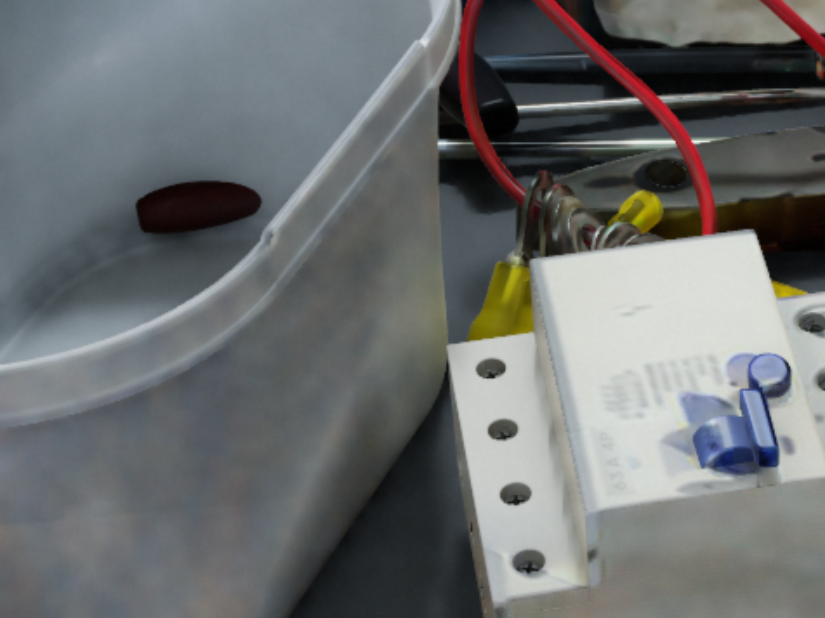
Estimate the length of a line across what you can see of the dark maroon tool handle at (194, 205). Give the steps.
Physical size ≈ 3.0 cm
Endpoints: (137, 215), (258, 195)
Size in pixels = √((258 - 137)² + (215 - 195)²) = 123 px
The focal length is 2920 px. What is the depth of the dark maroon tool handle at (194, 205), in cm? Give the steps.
Distance from the camera = focal length · physical size / size in pixels = 2920 · 3.0 / 123 = 71.2 cm
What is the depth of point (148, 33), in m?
0.687
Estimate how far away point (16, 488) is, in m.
0.548
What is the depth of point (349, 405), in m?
0.620
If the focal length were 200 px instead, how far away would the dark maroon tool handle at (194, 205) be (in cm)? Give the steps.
Distance from the camera = focal length · physical size / size in pixels = 200 · 3.0 / 123 = 4.9 cm
